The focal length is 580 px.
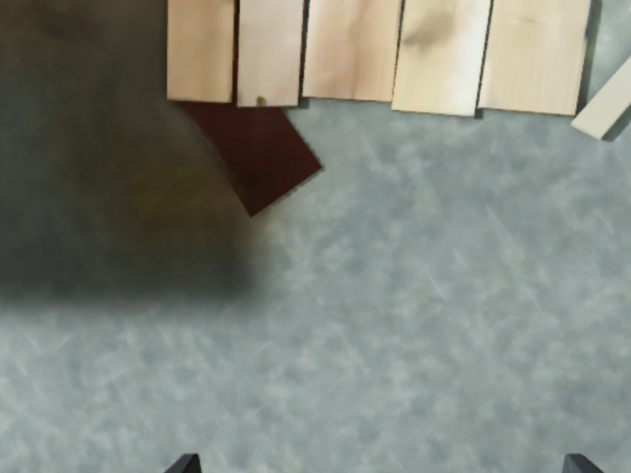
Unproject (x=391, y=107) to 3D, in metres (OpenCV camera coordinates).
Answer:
(0.058, -0.097, 0.432)

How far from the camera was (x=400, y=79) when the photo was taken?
429mm

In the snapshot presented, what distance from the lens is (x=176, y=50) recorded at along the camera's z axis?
465mm

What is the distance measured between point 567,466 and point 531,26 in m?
0.370

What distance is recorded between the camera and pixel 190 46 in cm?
46.2

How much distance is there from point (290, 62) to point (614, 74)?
23.6 centimetres

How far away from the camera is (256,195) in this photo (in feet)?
1.524

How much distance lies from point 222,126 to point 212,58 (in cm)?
5.2

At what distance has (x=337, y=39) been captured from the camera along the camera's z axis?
43.7 centimetres

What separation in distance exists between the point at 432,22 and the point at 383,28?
0.037 m

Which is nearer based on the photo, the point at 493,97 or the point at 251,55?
the point at 493,97

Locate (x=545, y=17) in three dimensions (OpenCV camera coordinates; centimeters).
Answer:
(16.4, -15.7, 40.2)

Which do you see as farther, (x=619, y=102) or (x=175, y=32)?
(x=175, y=32)

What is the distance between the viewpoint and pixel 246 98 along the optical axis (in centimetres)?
45.5

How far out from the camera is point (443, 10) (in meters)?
0.418

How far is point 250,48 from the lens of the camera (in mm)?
452
